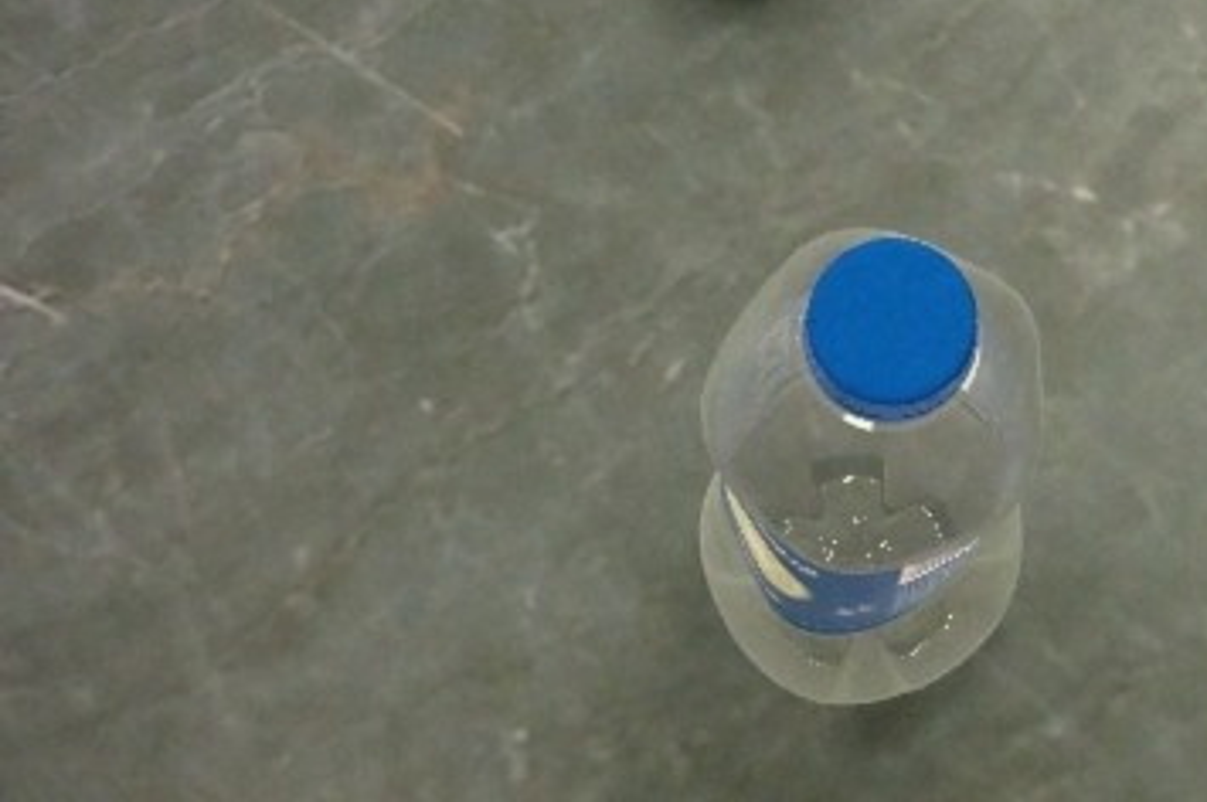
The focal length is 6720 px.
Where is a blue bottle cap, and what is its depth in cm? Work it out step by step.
Pixel: (882, 307)
Endpoints: (890, 237), (890, 420)
Span in the image = 420 - 237 = 183 px
Physical span: about 3.1 cm
Depth = focal length * physical span / span in the image = 6720 * 3.1 / 183 = 113.8 cm
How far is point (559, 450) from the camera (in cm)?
137.3
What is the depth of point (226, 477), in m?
1.366
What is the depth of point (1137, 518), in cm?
138.1
